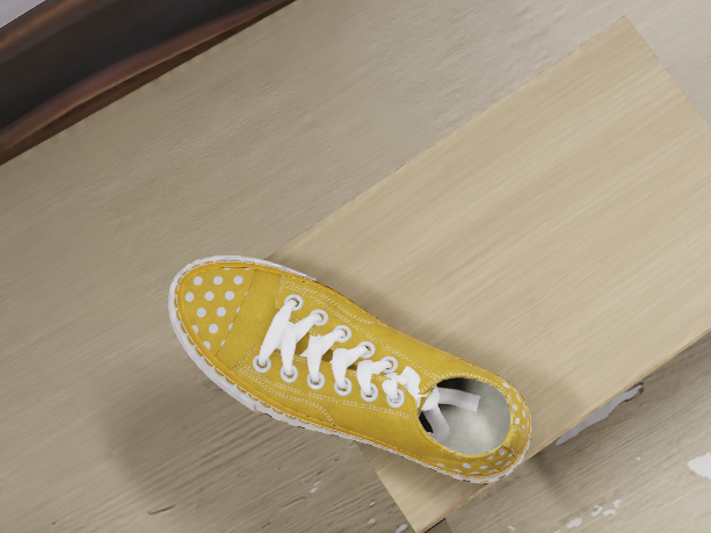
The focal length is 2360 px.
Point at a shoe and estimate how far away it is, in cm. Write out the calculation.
Pixel: (216, 303)
Edges: (170, 284), (517, 467)
Apparent span = sqrt((517 - 170)^2 + (467 - 284)^2) = 392 px
Real span: about 23.9 cm
Depth = focal length * real span / apparent span = 2360 * 23.9 / 392 = 143.9 cm
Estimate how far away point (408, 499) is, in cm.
144.1
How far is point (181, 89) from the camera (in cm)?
170.0
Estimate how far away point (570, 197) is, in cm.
149.3
